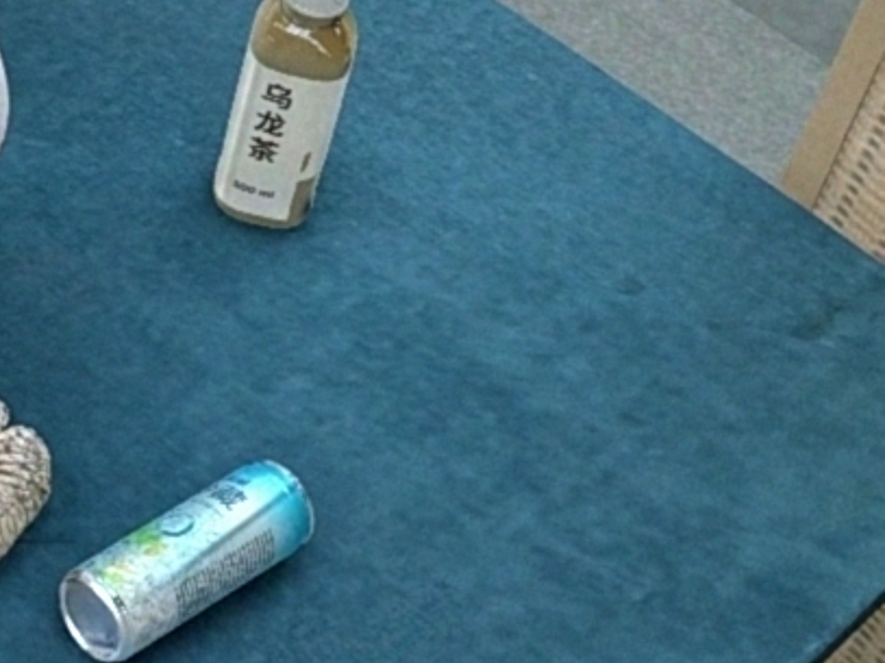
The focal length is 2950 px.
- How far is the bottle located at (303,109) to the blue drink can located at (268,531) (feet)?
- 1.0 feet
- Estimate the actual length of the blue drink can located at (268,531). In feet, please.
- 0.5 feet
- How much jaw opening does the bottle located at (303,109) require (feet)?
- 0.2 feet
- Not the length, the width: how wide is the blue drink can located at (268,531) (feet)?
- 0.2 feet
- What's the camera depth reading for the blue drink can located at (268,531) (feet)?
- 5.4 feet
